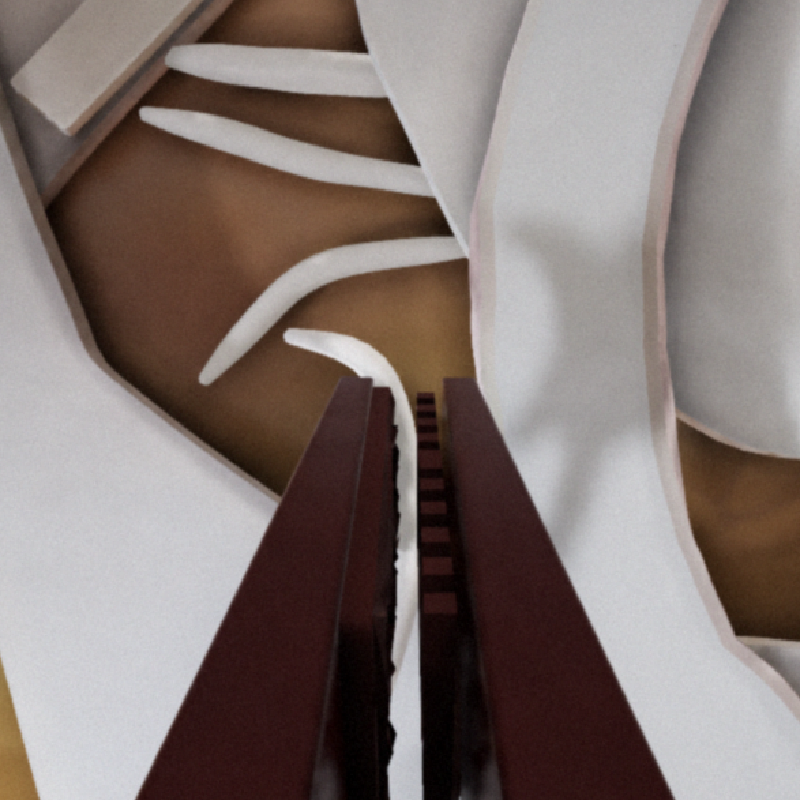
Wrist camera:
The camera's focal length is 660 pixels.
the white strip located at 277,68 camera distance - 11.2 cm.
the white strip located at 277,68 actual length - 3.6 cm.
